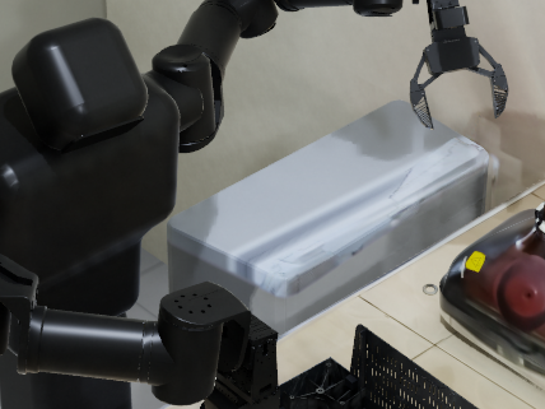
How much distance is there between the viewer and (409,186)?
316.0 cm

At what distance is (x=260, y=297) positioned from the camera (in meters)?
2.984

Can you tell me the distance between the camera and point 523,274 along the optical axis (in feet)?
8.793

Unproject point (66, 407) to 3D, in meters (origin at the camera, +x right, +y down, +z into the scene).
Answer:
(-0.309, 0.304, 2.832)

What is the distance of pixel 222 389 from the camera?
233.0cm

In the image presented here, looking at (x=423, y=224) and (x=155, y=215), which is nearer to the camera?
(x=155, y=215)

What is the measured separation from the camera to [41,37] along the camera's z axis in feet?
8.078

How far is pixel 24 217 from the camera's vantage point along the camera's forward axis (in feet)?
8.266

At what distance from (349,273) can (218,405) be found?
0.761 m

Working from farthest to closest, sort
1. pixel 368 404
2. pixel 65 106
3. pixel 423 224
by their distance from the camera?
1. pixel 423 224
2. pixel 368 404
3. pixel 65 106

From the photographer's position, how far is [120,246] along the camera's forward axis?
271.4 cm

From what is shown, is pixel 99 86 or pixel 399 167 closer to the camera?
pixel 99 86

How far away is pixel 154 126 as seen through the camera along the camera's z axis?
8.599 feet

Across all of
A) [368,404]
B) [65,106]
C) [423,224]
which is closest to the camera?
[65,106]

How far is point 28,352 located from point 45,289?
0.471 m

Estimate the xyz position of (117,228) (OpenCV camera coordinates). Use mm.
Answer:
(-220, 34, 2673)

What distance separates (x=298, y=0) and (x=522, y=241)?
0.544 meters

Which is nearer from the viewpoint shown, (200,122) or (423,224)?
(200,122)

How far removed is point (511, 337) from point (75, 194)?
2.158 feet

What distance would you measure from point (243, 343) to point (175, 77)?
0.596m

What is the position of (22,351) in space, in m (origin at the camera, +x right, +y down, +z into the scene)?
(-0.291, 0.170, 2.186)

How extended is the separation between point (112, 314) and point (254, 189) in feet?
1.451

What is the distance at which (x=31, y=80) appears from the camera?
97.21 inches
